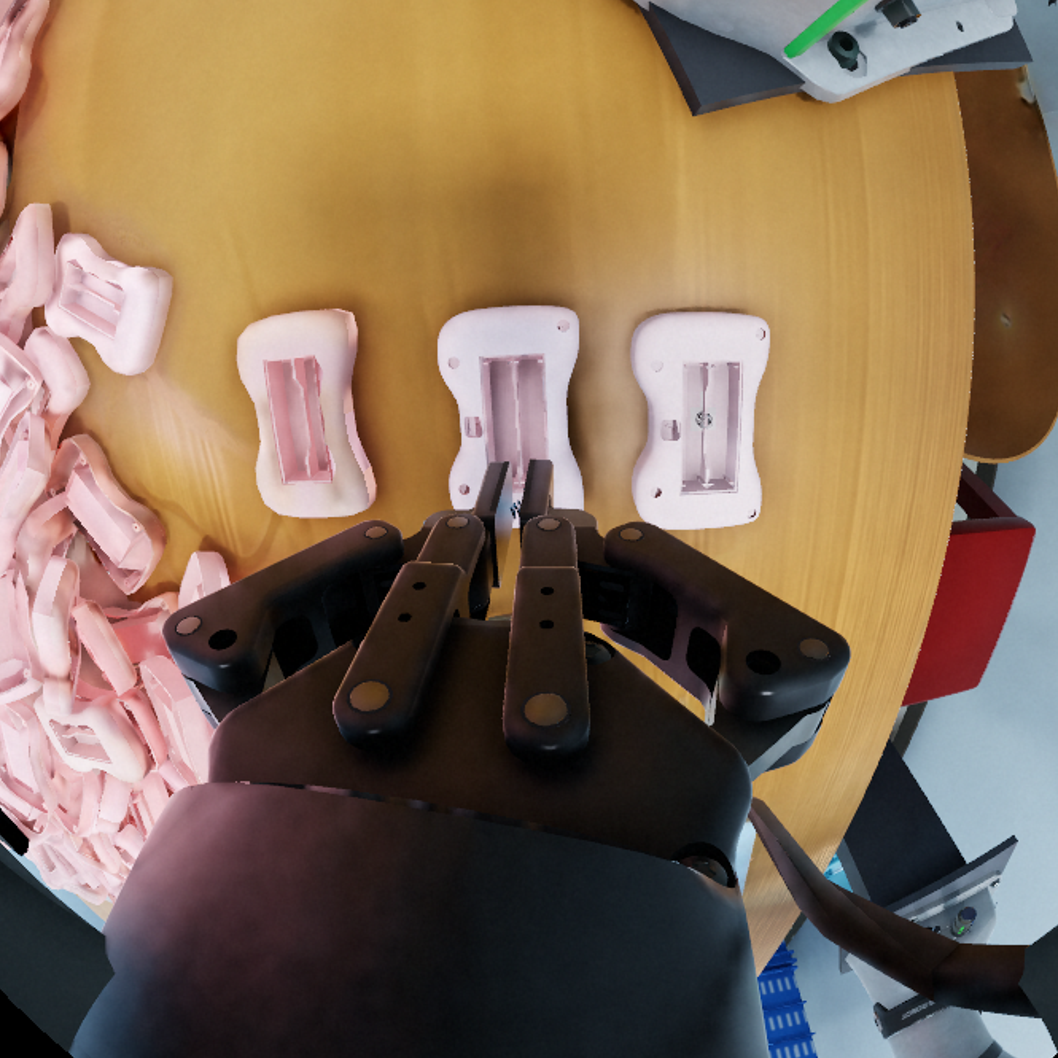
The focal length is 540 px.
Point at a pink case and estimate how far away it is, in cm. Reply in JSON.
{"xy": [104, 743], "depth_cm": 17.9}
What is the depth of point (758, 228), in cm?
18.9
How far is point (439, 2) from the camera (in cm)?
16.1
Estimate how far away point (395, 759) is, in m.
0.064
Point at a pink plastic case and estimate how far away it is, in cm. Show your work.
Position in the image: (694, 497)
Endpoints: (700, 312), (700, 528)
Span in pixels = 528 - 312 = 216 px
True span ≈ 8.3 cm
Depth = focal length · true span / span in pixels = 540 · 8.3 / 216 = 20.8 cm
